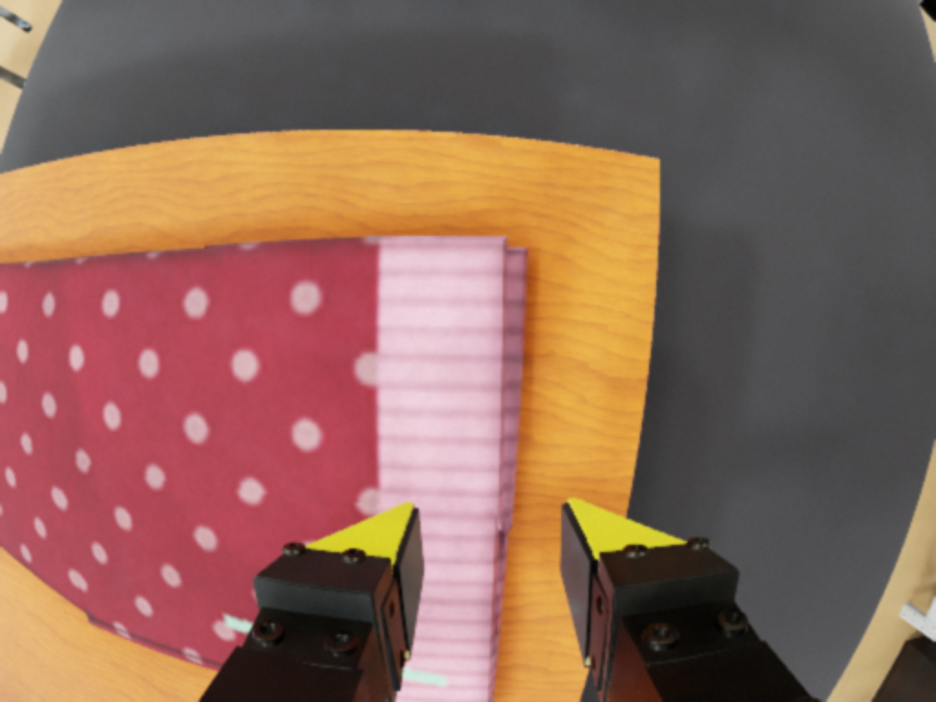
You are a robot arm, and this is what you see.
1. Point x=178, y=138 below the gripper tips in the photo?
no
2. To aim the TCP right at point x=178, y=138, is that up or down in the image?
up
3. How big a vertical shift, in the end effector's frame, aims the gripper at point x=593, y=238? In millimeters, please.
up 75
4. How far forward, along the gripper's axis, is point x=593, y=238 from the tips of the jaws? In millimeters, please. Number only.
23
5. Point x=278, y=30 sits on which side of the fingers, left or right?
left
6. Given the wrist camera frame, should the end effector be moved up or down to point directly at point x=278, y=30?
up
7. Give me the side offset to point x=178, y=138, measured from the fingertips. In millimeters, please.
left 163
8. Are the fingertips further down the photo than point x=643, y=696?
no
